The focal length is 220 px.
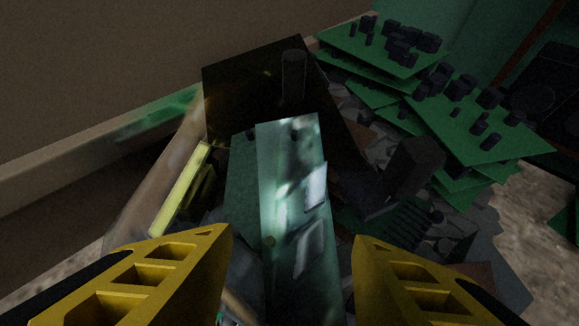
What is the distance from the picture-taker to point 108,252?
0.18m

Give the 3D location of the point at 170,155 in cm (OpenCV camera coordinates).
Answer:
(-11.6, -0.8, 22.0)

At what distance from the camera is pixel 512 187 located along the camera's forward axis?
347mm

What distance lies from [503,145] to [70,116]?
426 millimetres

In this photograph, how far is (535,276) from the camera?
10.54 inches

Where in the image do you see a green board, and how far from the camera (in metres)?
[297, 202], 0.148 metres

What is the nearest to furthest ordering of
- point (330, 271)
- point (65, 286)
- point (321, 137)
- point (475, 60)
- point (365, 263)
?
1. point (65, 286)
2. point (365, 263)
3. point (330, 271)
4. point (321, 137)
5. point (475, 60)

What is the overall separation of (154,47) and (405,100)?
298 mm

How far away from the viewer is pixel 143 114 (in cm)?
22.7

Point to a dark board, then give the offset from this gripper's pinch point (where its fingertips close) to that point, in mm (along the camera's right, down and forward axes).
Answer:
(239, 90), offset (-49, -100, 122)

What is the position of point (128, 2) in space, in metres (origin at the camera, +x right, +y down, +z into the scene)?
(-0.132, -0.132, 0.185)

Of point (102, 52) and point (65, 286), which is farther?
point (102, 52)

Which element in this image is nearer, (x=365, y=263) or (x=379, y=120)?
(x=365, y=263)

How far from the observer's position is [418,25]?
2.237 feet

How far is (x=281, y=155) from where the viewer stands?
169 mm

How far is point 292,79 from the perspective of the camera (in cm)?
18.4

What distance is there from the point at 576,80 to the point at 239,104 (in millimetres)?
1111

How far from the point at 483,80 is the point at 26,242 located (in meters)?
1.60

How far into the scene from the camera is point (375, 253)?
0.237 feet
